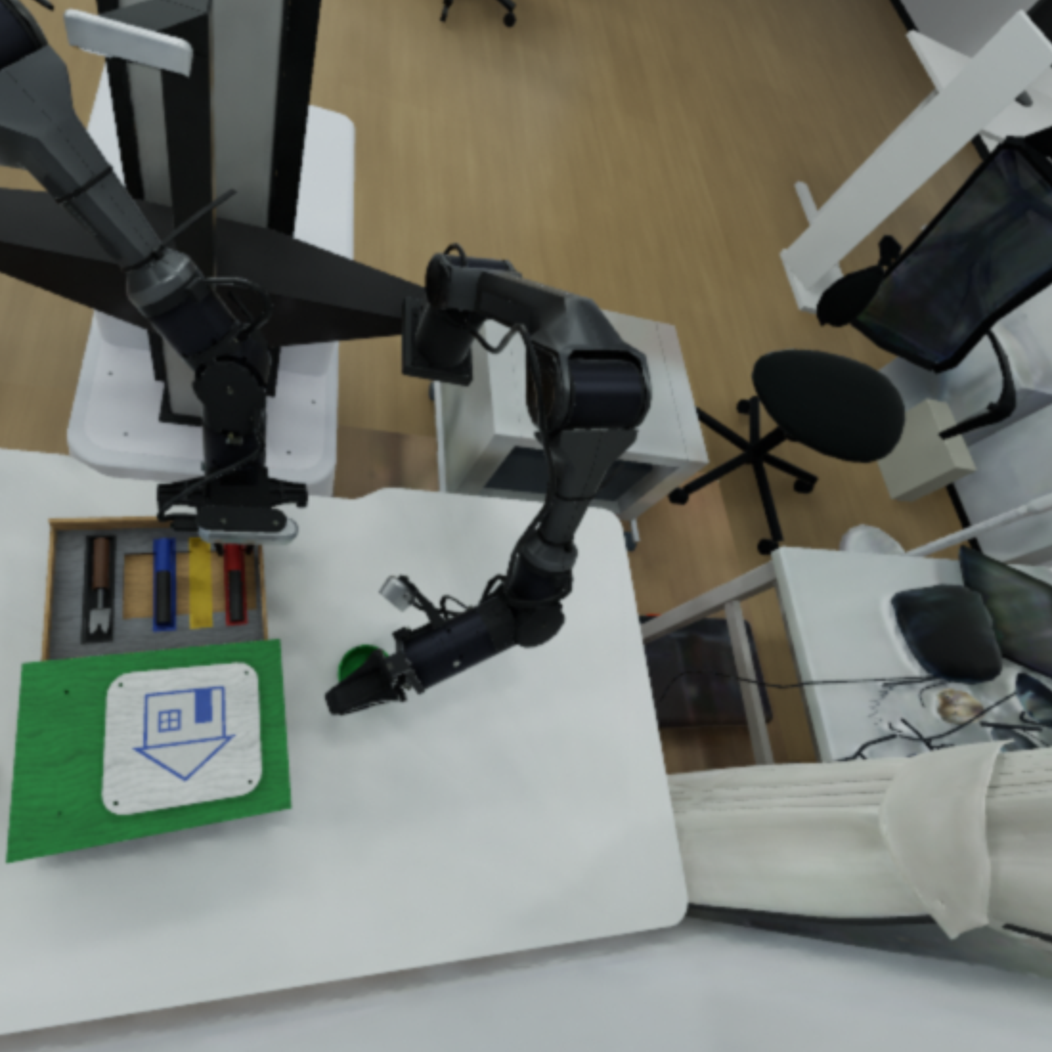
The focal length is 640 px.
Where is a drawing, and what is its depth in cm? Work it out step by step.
Pixel: (161, 750)
Endpoints: (173, 669), (186, 804)
Apparent span = sqrt((186 - 173)**2 + (804 - 669)**2) = 136 px
Real span ~ 12.7 cm
Depth = focal length * real span / apparent span = 640 * 12.7 / 136 = 59.8 cm
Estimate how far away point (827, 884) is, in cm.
67.0
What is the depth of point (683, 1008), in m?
0.562
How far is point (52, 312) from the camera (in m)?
1.659
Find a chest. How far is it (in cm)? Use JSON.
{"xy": [73, 813], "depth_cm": 56.4}
